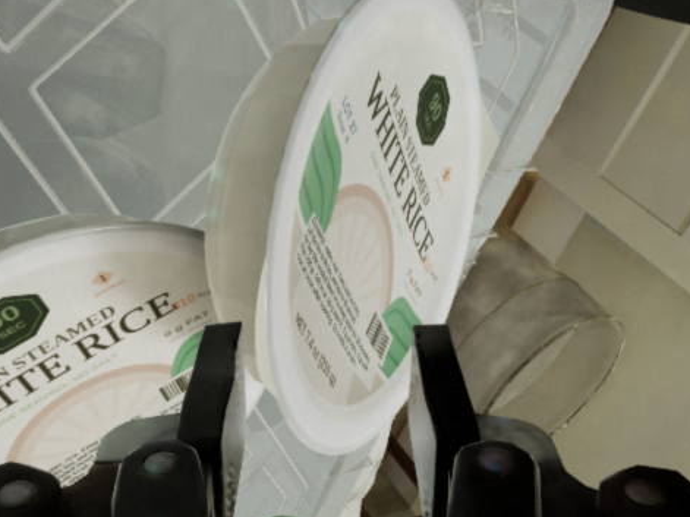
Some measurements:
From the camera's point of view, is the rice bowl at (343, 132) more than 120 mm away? yep
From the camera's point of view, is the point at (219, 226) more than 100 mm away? yep
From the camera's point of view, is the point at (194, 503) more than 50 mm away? yep
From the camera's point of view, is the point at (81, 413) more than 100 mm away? yep
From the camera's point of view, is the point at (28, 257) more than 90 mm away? yep
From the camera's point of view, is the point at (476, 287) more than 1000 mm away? yep
